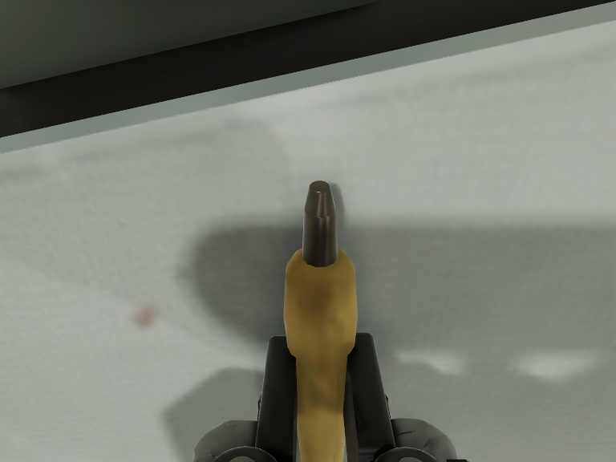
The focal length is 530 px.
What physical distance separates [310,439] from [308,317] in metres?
0.05

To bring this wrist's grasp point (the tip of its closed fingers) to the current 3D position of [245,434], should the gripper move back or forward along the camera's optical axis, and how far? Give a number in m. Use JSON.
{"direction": "back", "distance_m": 0.033}

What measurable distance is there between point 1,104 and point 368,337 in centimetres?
11.4

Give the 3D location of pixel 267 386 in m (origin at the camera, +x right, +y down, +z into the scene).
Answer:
(-0.008, 0.031, 0.106)

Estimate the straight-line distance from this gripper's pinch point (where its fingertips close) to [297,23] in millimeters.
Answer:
89

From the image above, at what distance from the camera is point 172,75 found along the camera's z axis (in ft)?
0.42

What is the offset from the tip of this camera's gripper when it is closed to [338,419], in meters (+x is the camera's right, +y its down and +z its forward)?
(0.004, 0.013, 0.000)

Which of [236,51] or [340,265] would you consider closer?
[340,265]

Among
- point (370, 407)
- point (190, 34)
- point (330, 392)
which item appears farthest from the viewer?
point (190, 34)

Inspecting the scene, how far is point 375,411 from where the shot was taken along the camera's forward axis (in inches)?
3.82

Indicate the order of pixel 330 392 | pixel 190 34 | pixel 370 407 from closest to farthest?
pixel 370 407 → pixel 330 392 → pixel 190 34

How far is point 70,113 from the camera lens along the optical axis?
4.82 inches

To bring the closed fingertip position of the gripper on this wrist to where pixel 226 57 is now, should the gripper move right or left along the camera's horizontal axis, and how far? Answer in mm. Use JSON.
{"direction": "left", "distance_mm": 23}

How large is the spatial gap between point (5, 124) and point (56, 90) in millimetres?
19

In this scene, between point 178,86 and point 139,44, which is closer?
point 178,86

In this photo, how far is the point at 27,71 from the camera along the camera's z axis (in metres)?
0.15

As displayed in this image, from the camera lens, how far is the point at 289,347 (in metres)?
0.12

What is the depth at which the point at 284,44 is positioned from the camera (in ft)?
0.42

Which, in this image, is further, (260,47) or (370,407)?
(260,47)

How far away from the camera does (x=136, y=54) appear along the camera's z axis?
0.15 m

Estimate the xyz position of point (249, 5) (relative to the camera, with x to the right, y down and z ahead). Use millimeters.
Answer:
(-16, -60, 140)

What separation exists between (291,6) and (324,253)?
7.7 centimetres

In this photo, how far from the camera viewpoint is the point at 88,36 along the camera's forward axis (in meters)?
0.14

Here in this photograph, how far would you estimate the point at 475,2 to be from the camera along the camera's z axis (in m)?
0.12

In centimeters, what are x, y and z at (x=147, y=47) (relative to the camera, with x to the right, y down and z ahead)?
(-4.5, -5.1, 14.6)

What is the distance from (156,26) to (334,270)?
0.09 metres
